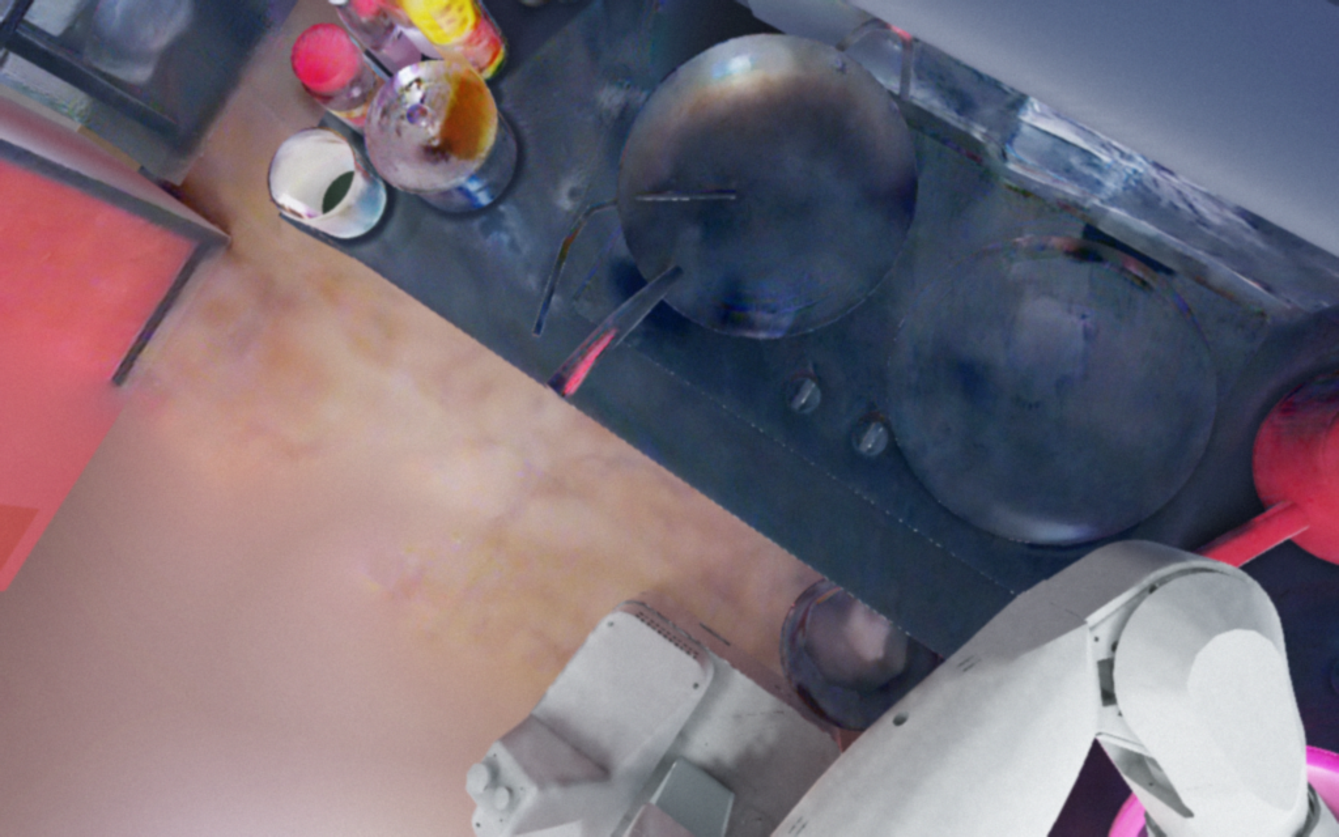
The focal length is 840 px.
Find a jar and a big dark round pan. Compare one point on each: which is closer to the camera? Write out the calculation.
Jar: at (358, 83), depth ≈ 104.7 cm
Big dark round pan: at (1070, 379), depth ≈ 92.7 cm
Comparison: 92.7 < 104.7
Answer: big dark round pan
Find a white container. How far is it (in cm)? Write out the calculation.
Pixel: (304, 171)
Opposite edges: (294, 219), (359, 154)
Size in pixels = sqrt((359 - 294)^2 + (219 - 154)^2) = 92 px
Physical size ≈ 11.7 cm
Depth = focal length * physical size / size in pixels = 840 * 11.7 / 92 = 106.8 cm
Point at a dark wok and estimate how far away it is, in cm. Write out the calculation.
Pixel: (813, 103)
Opposite edges: (685, 60), (766, 338)
Size in pixels = sqrt((766 - 685)^2 + (338 - 60)^2) = 290 px
Physical size ≈ 32.1 cm
Depth = focal length * physical size / size in pixels = 840 * 32.1 / 290 = 93.0 cm
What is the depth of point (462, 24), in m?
1.02
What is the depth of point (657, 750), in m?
1.41
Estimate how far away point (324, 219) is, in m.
1.07
